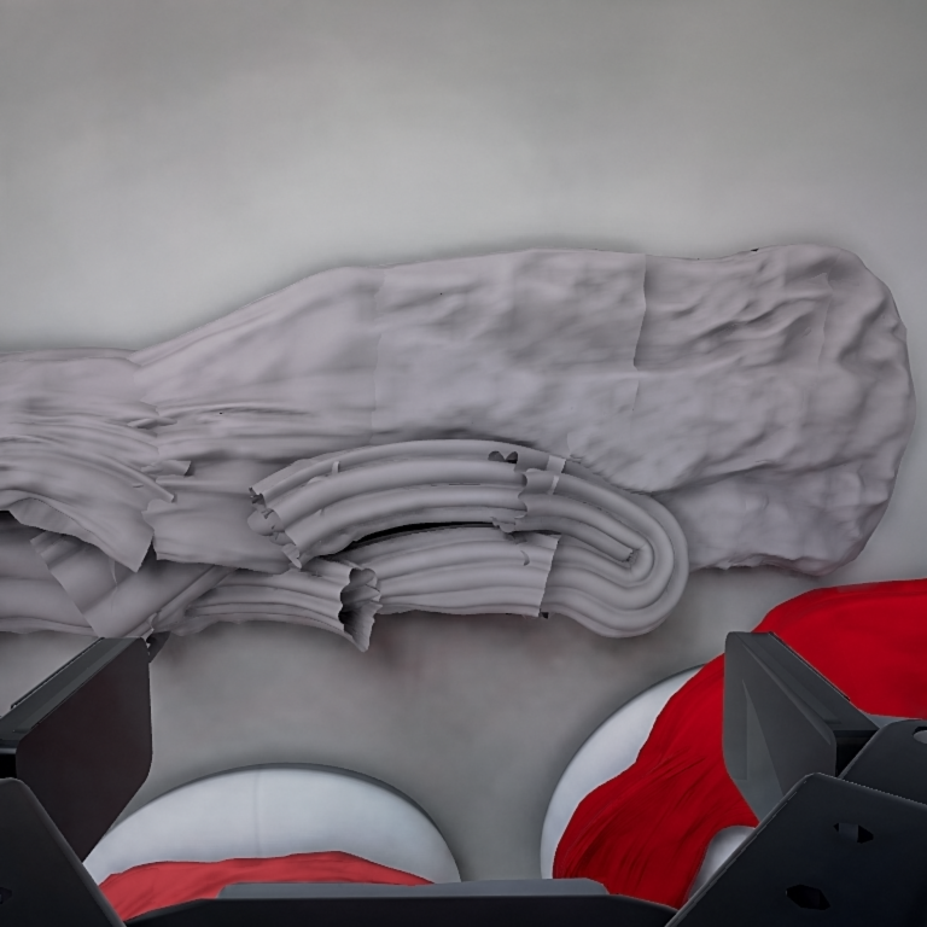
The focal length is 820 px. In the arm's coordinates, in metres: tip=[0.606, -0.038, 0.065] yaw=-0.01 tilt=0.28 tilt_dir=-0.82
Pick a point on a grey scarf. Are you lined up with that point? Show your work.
Grey scarf: at (459, 429)
Going straight down, the gripper lands at: (368, 440)
Offset right in the image ≈ 0.031 m
Offset up in the image ≈ 0.001 m
Image right, in the arm's axes = (cos(yaw), sin(yaw)) = (cos(-0.01), sin(-0.01)) = (1.000, -0.010)
Image up, in the arm's axes = (-sin(yaw), cos(yaw)) = (0.010, 1.000)
Move = offset right * image right + offset up * image up = 0.031 * (1.000, -0.010) + 0.001 * (0.010, 1.000) = (0.031, 0.001) m
New position = tip + move = (0.606, -0.038) + (0.031, 0.001) = (0.637, -0.037) m
Length of the move = sqrt(0.031^2 + 0.001^2) = 0.031 m
Lined up (within 0.02 m)? 0.031 >= 0.02, so no
